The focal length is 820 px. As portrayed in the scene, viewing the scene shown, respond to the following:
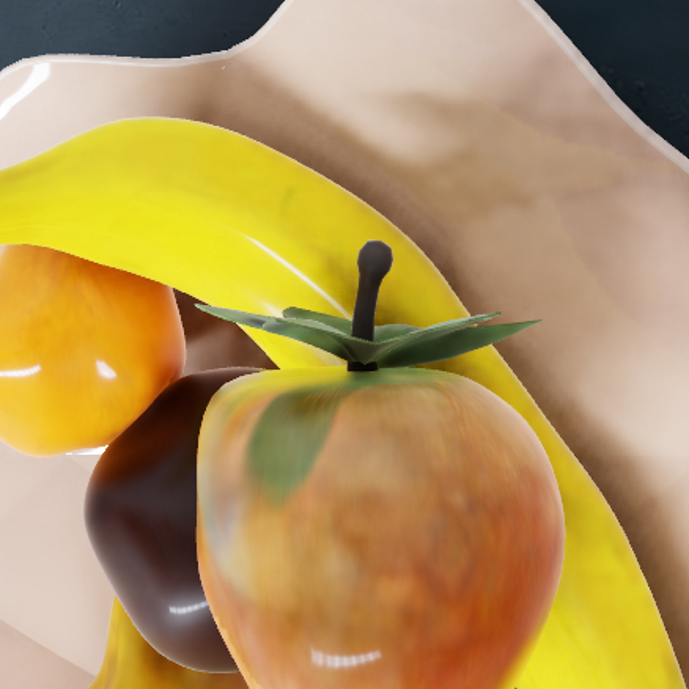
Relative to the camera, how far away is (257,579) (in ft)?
0.309

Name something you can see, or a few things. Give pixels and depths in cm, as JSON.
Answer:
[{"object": "red strawberry", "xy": [441, 584], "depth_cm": 9.0}]

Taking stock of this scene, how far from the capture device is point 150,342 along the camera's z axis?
0.151 m

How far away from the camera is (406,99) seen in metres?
0.135

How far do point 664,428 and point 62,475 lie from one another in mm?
152

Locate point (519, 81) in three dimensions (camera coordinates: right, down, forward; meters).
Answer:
(0.026, -0.040, 0.118)

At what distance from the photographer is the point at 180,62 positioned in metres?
0.151

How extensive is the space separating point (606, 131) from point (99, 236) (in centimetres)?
8.3

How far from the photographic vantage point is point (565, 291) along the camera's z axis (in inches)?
5.63

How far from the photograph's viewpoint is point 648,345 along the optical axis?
0.135 metres

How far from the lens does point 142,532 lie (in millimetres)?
143

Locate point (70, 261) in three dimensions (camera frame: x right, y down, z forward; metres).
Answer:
(-0.050, -0.015, 0.144)

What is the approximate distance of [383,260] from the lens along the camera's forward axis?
11.1cm
